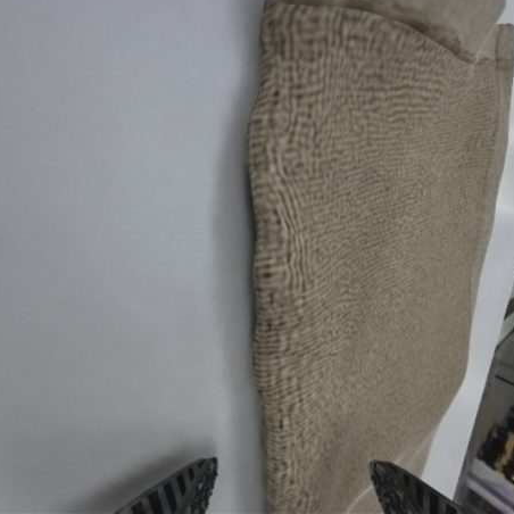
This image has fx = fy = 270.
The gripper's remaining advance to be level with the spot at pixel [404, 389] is 5 cm.
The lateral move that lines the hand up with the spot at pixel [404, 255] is 5 cm right.
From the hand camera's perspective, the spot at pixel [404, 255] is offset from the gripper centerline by 4 cm up.
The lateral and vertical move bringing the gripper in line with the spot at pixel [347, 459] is 3 cm right and 4 cm down.
